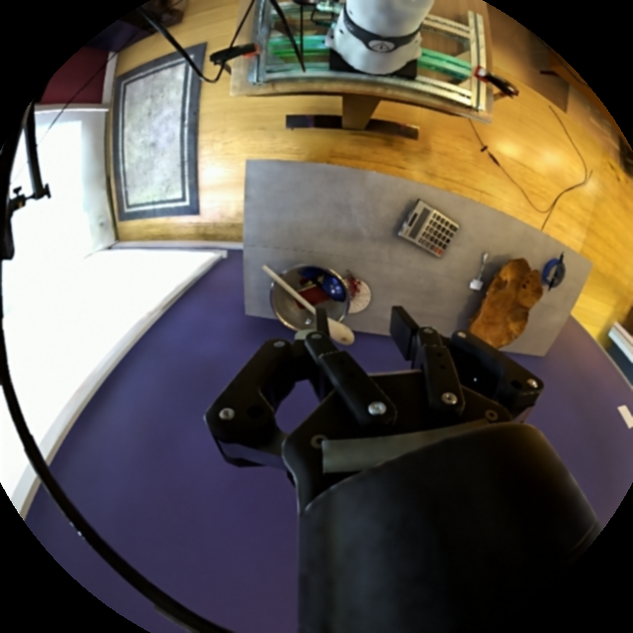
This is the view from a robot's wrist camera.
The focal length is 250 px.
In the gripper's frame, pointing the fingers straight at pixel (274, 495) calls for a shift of 4.0 in to the left and 14.1 in down.
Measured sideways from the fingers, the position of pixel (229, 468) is 7.4 in to the left.
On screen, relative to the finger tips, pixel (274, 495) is lower.
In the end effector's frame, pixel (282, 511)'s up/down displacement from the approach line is 14.3 in down.
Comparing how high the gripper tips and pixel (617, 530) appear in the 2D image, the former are higher.
